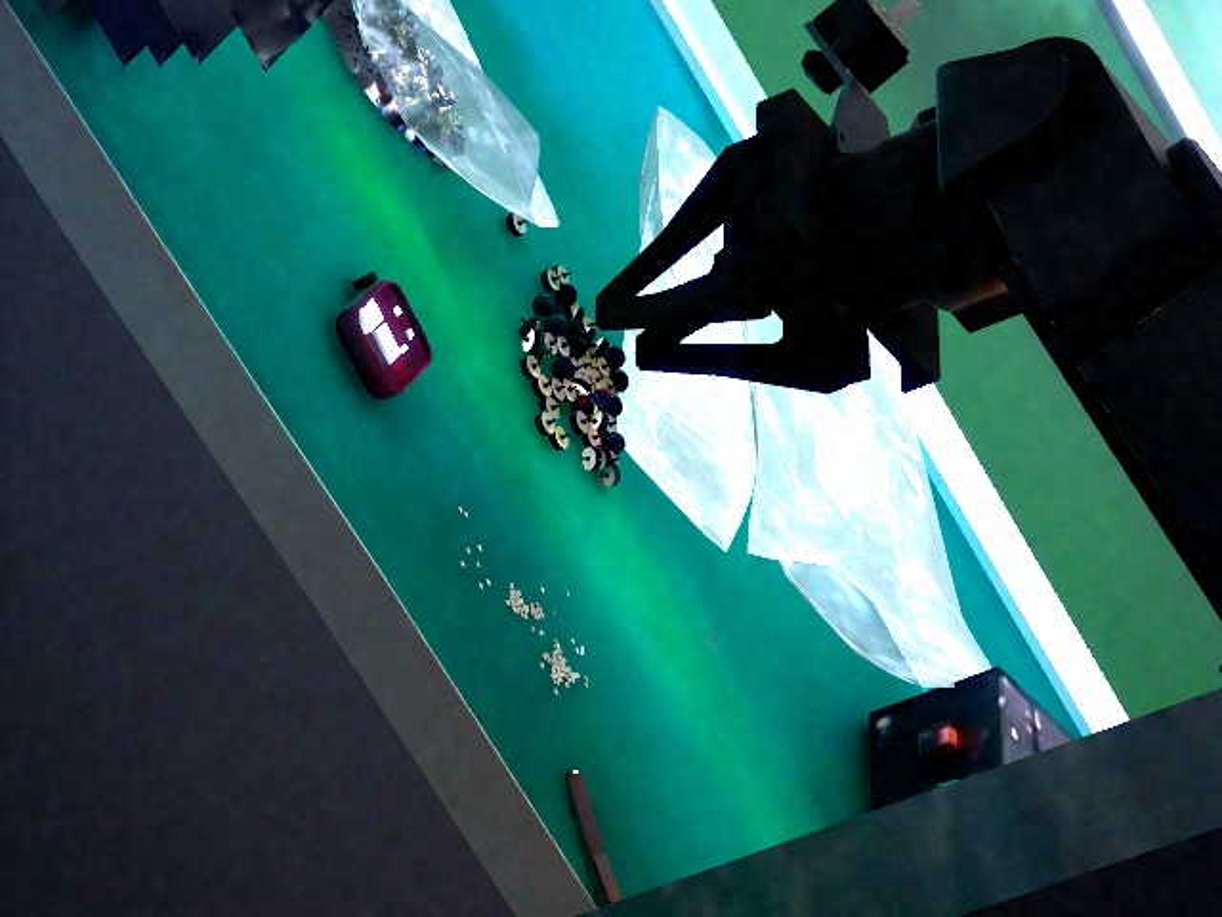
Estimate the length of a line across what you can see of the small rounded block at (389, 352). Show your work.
Real span ≈ 3.5 cm
Endpoints: (359, 294), (408, 387)
Apparent span = √((408 - 359)² + (387 - 294)²) = 105 px
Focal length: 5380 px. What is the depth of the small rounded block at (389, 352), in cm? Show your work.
Distance from the camera = focal length × real span / apparent span = 5380 × 3.5 / 105 = 179.3 cm
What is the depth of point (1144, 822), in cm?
124.7
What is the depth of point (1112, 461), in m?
2.325
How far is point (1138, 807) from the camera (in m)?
1.256
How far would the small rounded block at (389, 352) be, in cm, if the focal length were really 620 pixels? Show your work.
Distance from the camera = focal length × real span / apparent span = 620 × 3.5 / 105 = 20.7 cm
